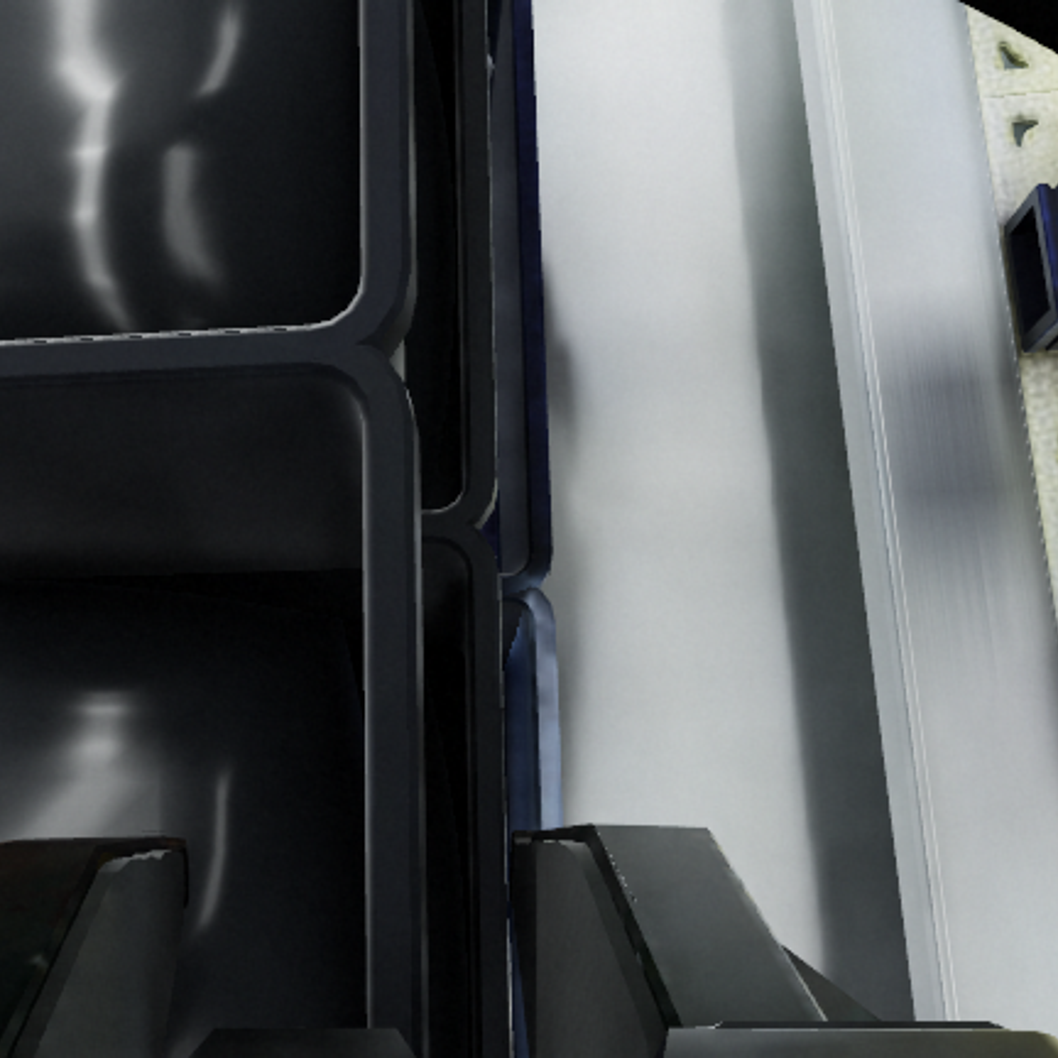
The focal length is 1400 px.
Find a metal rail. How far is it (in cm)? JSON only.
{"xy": [983, 941], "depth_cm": 19.7}
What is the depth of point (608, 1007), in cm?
6.9
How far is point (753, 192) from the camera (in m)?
0.287
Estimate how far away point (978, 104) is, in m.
0.222
